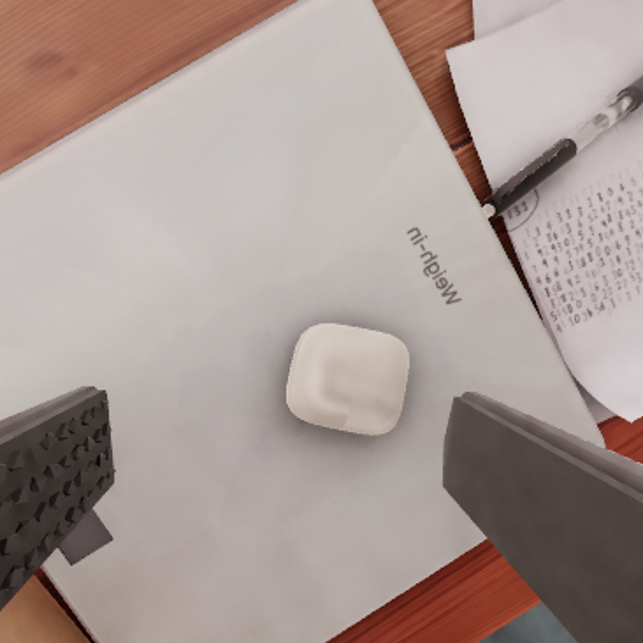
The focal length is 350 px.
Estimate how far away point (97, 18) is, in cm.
16.7
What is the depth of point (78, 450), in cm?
7.0
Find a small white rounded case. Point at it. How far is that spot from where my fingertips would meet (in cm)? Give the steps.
Where the fingertips would meet: pixel (280, 440), depth ≈ 8.7 cm
Small white rounded case: pixel (329, 394), depth ≈ 13.7 cm
Ahead = object depth − fingertip depth = 13.7 − 8.7 = 5.0 cm
Right of the fingertips ≈ 1.9 cm
Down from the fingertips ≈ -0.8 cm
Total distance = √(ahead² + right² + down²) = √(5.0² + 1.9² + (-0.8)²) = 5.4 cm
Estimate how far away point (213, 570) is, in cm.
16.4
